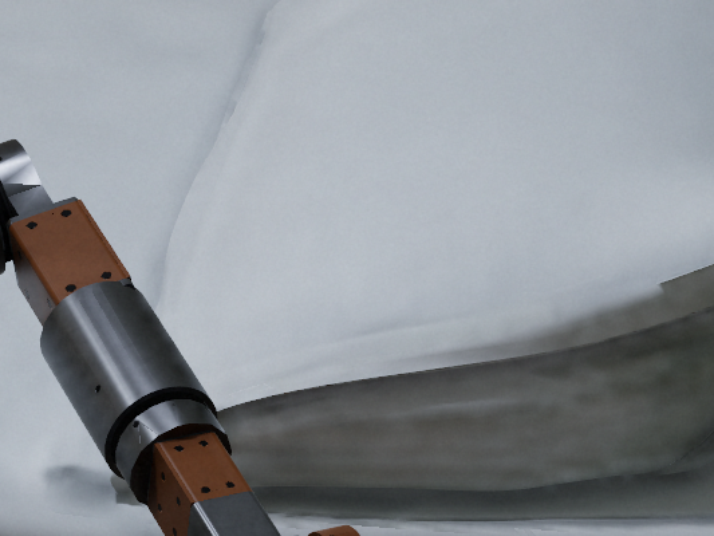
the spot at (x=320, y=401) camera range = 6 ft
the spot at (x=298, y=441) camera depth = 6 ft
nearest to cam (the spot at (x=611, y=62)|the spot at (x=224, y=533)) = the spot at (x=224, y=533)
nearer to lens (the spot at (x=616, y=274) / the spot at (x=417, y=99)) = the spot at (x=616, y=274)
